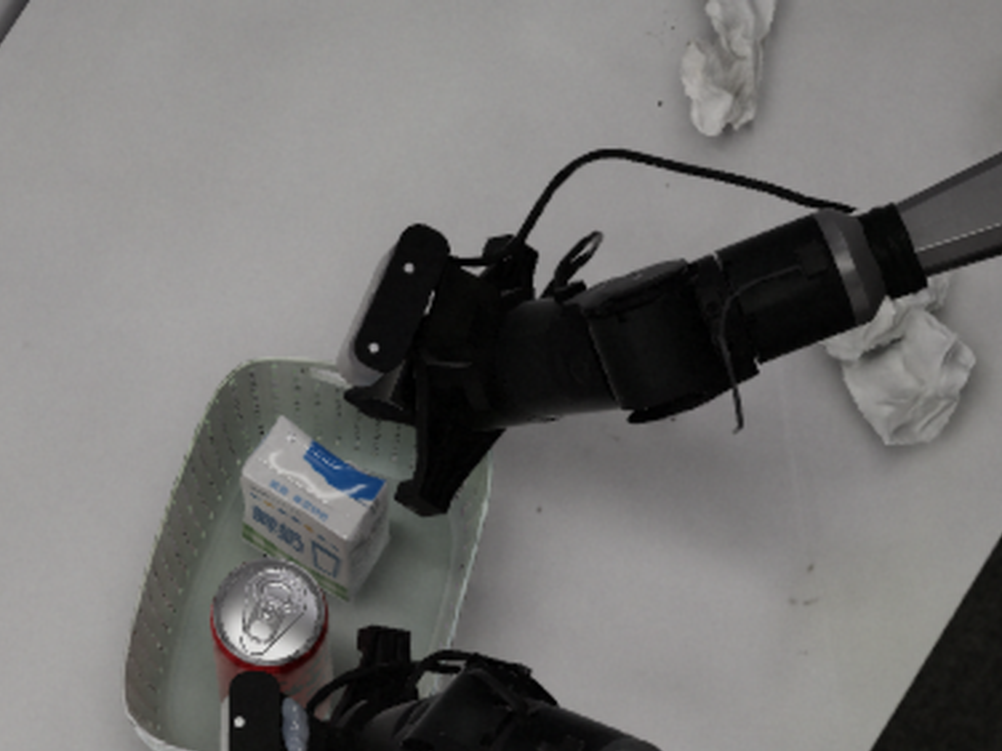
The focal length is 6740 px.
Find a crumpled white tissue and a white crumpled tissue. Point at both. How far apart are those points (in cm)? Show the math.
Crumpled white tissue: pixel (904, 382), depth: about 342.4 cm
White crumpled tissue: pixel (715, 86), depth: about 345.7 cm
Gap across the image: about 17.9 cm
Depth gap = 345.7 - 342.4 = 3.3 cm
Total distance = sqrt(gap across the image^2 + depth gap^2) = sqrt(17.9^2 + 3.3^2) = 18.2 cm
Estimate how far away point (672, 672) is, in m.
3.393
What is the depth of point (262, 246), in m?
3.446
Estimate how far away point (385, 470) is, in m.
3.375
